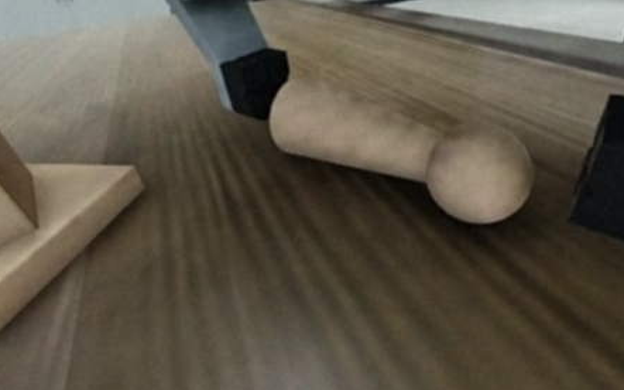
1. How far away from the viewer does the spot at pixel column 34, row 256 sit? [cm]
About 7.1 cm.
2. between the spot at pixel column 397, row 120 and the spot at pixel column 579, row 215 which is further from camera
The spot at pixel column 397, row 120.
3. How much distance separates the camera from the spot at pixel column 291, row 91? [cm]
About 8.0 cm.
